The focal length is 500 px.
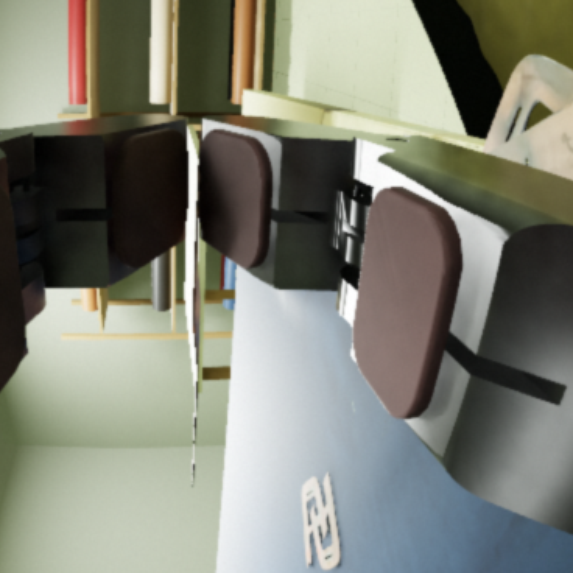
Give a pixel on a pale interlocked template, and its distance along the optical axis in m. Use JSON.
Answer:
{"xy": [324, 513], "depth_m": 0.509}

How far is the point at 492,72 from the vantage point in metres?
0.76

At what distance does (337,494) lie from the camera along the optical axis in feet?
1.58

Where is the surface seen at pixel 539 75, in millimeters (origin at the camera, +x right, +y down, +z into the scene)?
(119, -90, 197)

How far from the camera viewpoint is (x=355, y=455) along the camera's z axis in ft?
1.43

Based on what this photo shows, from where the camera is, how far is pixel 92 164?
91mm

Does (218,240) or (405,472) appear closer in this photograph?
(218,240)

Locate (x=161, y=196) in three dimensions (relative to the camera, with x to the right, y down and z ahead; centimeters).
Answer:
(-2.9, -2.0, 11.2)

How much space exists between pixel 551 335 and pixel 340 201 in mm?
60

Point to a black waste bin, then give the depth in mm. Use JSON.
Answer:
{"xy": [475, 95], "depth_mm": 728}

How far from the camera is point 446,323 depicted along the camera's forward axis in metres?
0.06

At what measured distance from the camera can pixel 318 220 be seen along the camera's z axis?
10.6 centimetres

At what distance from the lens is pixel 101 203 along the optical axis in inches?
3.73

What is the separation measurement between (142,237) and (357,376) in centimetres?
35.4

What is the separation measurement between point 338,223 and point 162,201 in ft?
0.14

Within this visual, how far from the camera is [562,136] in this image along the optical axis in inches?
7.32

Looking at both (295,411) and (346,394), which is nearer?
(346,394)

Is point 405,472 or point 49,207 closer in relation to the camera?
point 49,207

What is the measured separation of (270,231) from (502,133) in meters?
0.18
